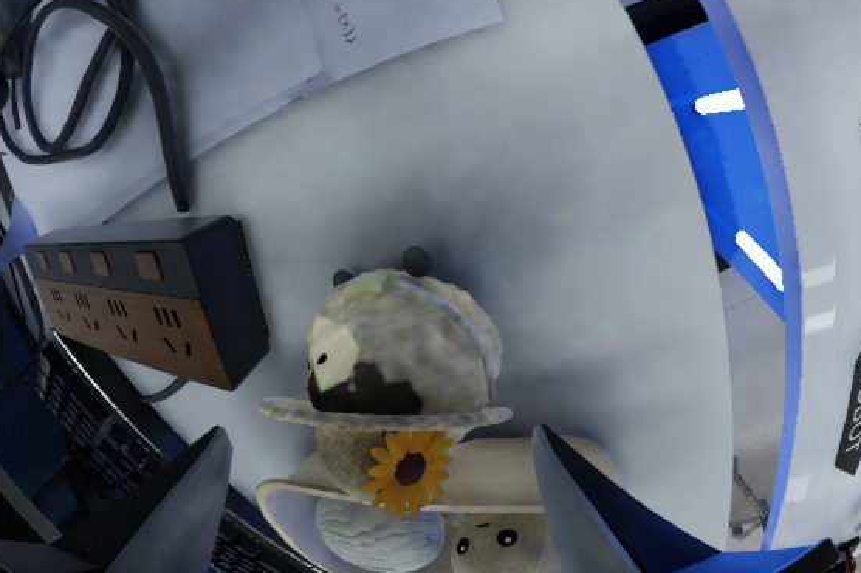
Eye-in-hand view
Lateral offset, tool tip to the plush toy at 440,349? Round it.
=> right 2 centimetres
Is the gripper's aim off the rectangular box at 177,318 by no more than 4 centimetres?
=> no
Measure the gap from the fingertips to the black cable at 120,8. Round it.
=> about 19 centimetres
How much does the wrist need to advance for the fingertips to be even with the rectangular box at 177,318? Round it.
=> about 5 centimetres
What is the distance between the camera and the plush toy at 440,349? Round it.
=> about 10 centimetres
How far left or right of the fingertips is the surface at 431,567? Round it.
=> right 2 centimetres
How far should I advance the hand so its fingertips are level with the surface at 431,567? Round it.
=> about 3 centimetres
